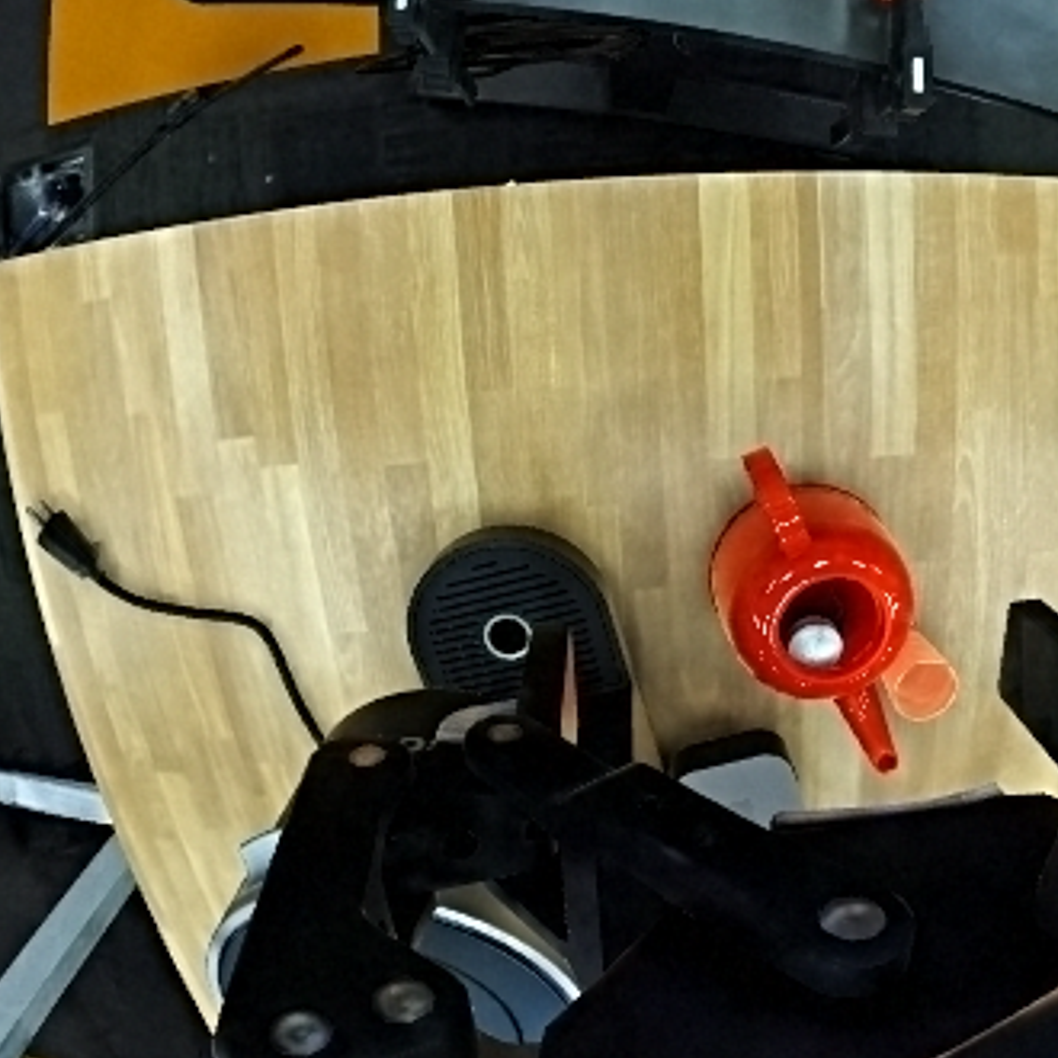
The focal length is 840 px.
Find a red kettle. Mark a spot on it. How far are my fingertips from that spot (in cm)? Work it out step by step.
Where the fingertips would meet: at (787, 636), depth ≈ 16.9 cm
Red kettle: at (758, 556), depth ≈ 41.9 cm
Ahead = object depth - fingertip depth = 41.9 - 16.9 = 25.0 cm
Right of the fingertips ≈ 2.7 cm
Down from the fingertips ≈ 1.5 cm
Distance = √(ahead² + right² + down²) = √(25.0² + 2.7² + 1.5²) = 25.2 cm
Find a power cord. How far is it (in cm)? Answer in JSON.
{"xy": [62, 549], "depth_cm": 46.0}
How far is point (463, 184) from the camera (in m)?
1.139
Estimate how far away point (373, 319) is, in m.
0.453
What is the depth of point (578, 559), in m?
0.467
